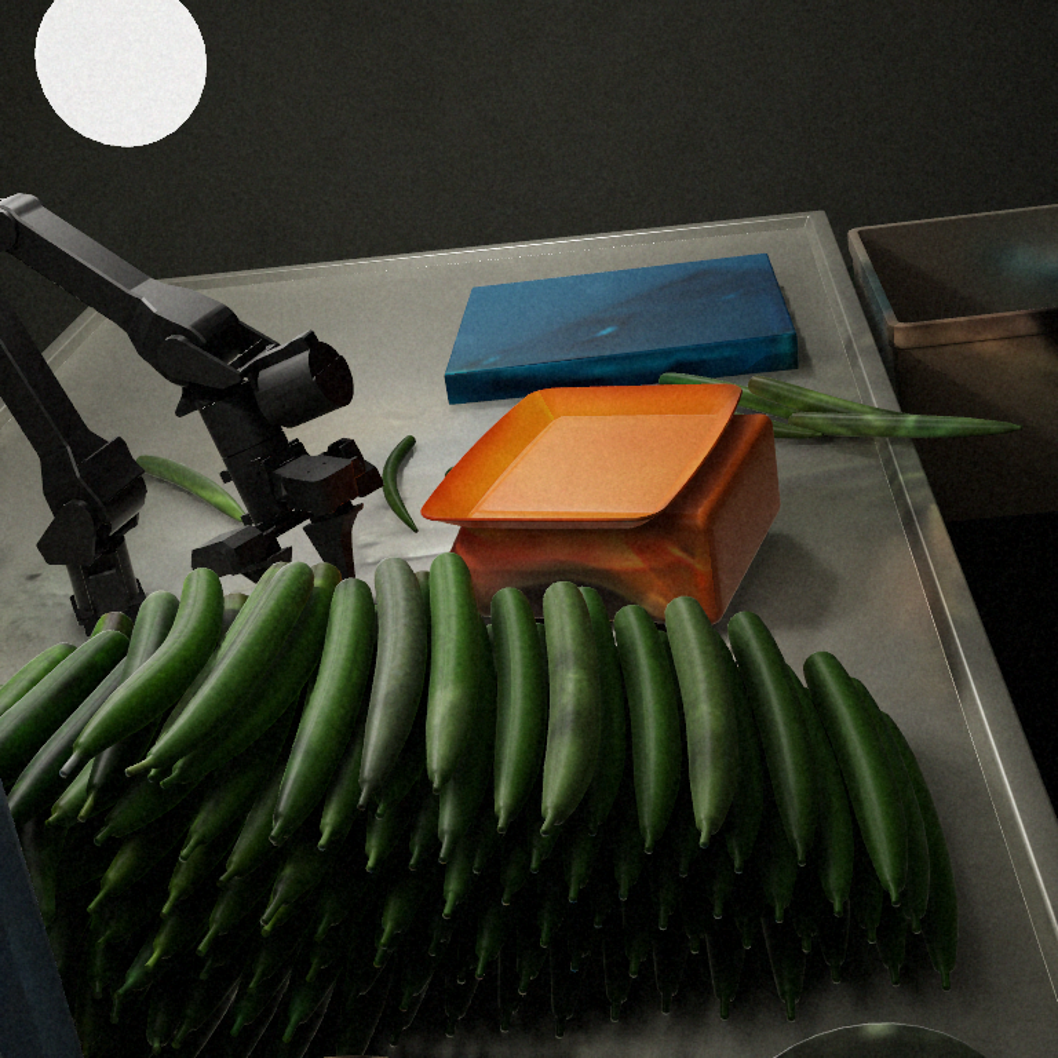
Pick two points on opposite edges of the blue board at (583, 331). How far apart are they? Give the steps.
Actual span ≈ 40.3 cm
Edge pixels: (453, 345), (787, 310)
Span in the image = √((787 - 453)² + (345 - 310)²) = 336 px
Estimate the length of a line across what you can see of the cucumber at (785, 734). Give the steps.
Actual span ≈ 2.9 cm
Edge pixels: (762, 742), (808, 728)
Span in the image = √((808 - 762)² + (742 - 728)²) = 48 px
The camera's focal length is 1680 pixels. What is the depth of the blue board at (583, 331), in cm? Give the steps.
Depth = focal length · actual span / span in the image = 1680 · 40.3 / 336 = 201.5 cm
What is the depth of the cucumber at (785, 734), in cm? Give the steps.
Depth = focal length · actual span / span in the image = 1680 · 2.9 / 48 = 101.5 cm
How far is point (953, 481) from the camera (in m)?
2.050
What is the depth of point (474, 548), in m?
1.402
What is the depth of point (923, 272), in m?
2.368
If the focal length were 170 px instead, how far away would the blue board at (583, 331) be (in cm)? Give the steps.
Depth = focal length · actual span / span in the image = 170 · 40.3 / 336 = 20.4 cm
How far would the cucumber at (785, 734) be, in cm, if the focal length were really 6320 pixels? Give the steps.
Depth = focal length · actual span / span in the image = 6320 · 2.9 / 48 = 381.8 cm
